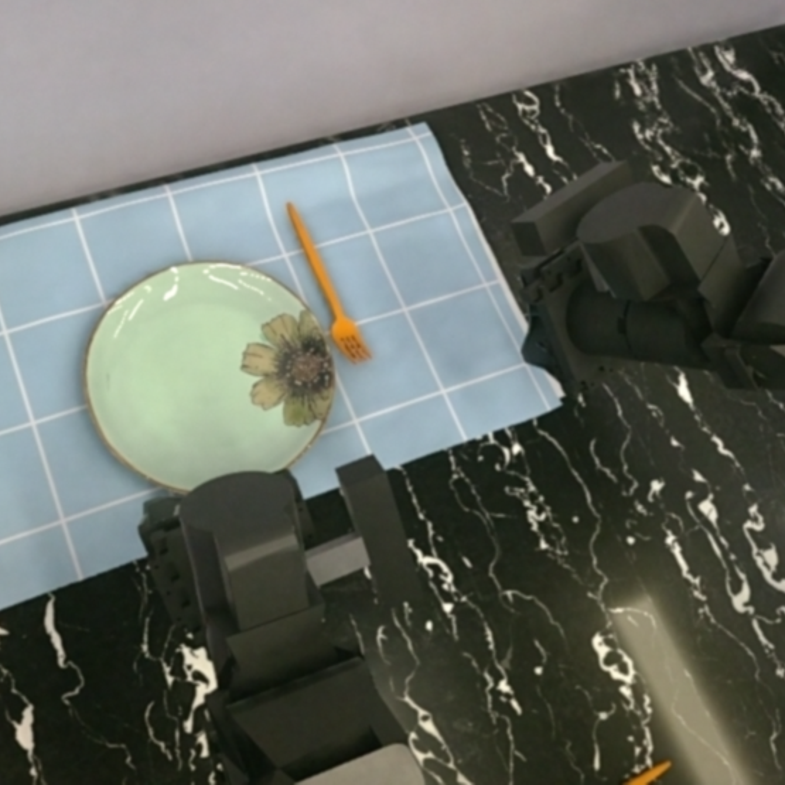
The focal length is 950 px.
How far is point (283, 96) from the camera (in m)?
0.858
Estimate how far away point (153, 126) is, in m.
0.817
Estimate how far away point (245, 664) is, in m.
0.447
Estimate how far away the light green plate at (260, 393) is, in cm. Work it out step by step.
Physical size ≈ 19.9 cm
Edges: (86, 402), (327, 342)
Apparent size = √((327 - 86)² + (402 - 342)²) = 248 px
Depth = focal length × physical size / apparent size = 950 × 19.9 / 248 = 76.2 cm
